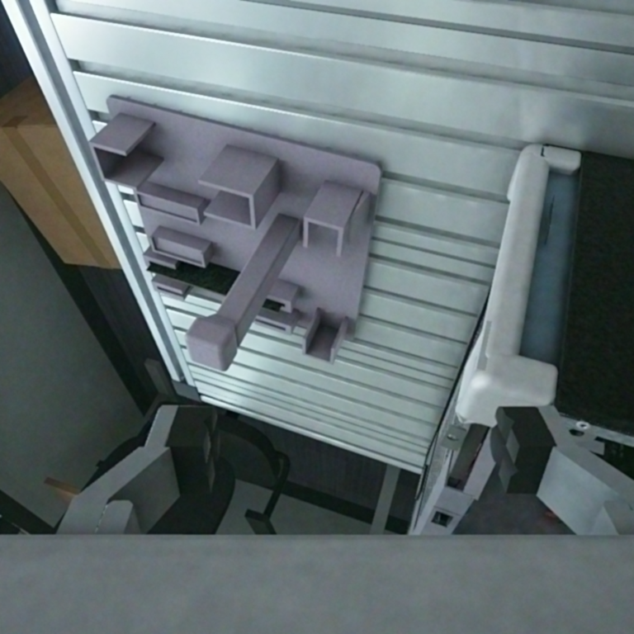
> On which side, left or right, of the fingers is the spot at pixel (267, 114)?
Left.
> How much reach is still needed along the approach axis to get level with the parts holder tray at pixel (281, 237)?
25.8 cm.
> At what distance from the camera does the spot at pixel (347, 66) appear?
31.0 cm.
> What's the depth of the spot at pixel (267, 114) in this frame?
35.6 cm.
> What distance separates the spot at pixel (300, 91) from the camera?
33.4 cm.
